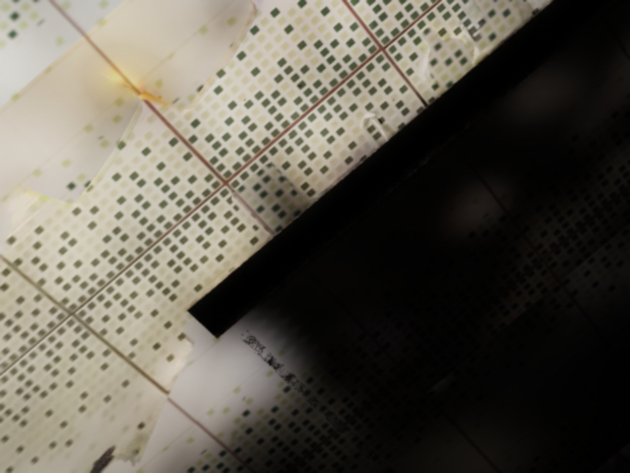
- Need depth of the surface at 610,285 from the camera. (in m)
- 2.75 meters
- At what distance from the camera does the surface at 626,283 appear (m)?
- 2.76 meters
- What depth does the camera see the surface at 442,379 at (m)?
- 2.70 meters
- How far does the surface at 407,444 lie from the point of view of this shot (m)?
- 2.76 meters
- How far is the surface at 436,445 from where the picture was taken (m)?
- 2.79 meters
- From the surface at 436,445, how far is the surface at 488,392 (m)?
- 0.14 meters
